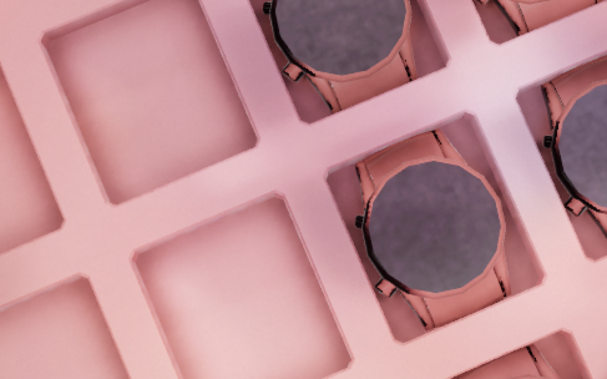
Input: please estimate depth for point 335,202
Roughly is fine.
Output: It's roughly 48 centimeters from the lens.
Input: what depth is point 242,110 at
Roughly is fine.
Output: It's 48 centimeters away.
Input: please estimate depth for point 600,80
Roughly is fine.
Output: That's 48 centimeters.
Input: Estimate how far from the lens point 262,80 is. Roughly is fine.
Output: It's roughly 47 centimeters from the lens.
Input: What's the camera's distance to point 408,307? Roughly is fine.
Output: 48 centimeters, roughly.
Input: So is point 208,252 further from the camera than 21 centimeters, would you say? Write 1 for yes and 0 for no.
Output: 1
